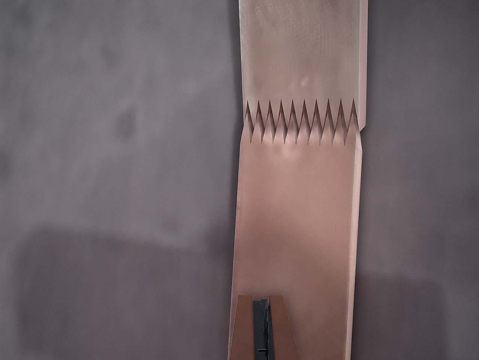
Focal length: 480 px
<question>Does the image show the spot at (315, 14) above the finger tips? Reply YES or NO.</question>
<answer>YES</answer>
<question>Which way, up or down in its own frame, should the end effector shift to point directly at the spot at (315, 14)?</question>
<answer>up</answer>
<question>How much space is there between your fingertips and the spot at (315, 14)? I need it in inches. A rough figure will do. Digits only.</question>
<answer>4</answer>
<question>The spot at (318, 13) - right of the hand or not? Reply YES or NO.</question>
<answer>YES</answer>
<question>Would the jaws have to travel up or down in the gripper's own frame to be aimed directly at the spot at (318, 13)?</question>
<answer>up</answer>
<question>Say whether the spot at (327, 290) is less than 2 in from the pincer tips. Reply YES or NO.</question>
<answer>YES</answer>
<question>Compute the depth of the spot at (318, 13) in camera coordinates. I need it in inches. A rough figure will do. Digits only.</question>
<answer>6</answer>
